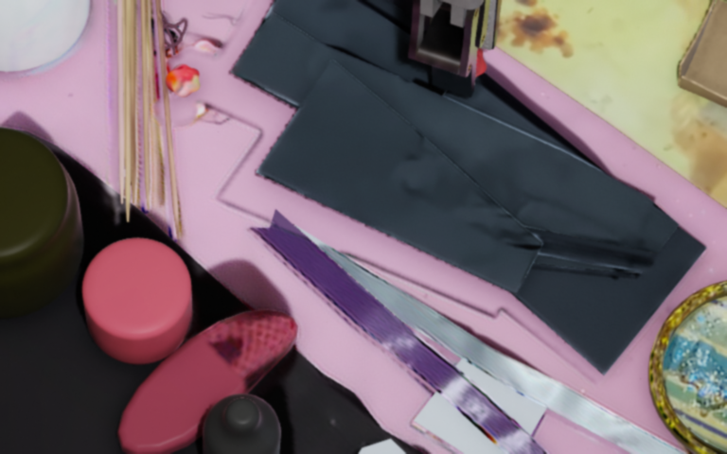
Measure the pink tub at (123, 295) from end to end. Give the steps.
True span ~ 7.0 cm
Edge pixels: (133, 238), (141, 364)
Span in the image = sqrt((141 - 133)**2 + (364 - 238)**2) = 126 px
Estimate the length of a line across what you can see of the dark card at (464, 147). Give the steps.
True span ~ 26.1 cm
Edge pixels: (254, 36), (659, 250)
Span in the image = sqrt((659 - 254)**2 + (250 - 36)**2) = 458 px
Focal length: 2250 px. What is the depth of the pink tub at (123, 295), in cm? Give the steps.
Distance from the camera = focal length * true span / span in the image = 2250 * 7.0 / 126 = 125.0 cm
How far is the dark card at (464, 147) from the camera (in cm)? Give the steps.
Distance from the camera = focal length * true span / span in the image = 2250 * 26.1 / 458 = 128.2 cm
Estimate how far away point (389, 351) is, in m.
1.247
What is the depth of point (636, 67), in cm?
132.5
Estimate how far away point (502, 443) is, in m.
1.229
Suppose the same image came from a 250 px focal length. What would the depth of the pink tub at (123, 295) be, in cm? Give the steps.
Distance from the camera = focal length * true span / span in the image = 250 * 7.0 / 126 = 13.9 cm
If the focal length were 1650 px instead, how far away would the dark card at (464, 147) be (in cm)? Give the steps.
Distance from the camera = focal length * true span / span in the image = 1650 * 26.1 / 458 = 94.0 cm
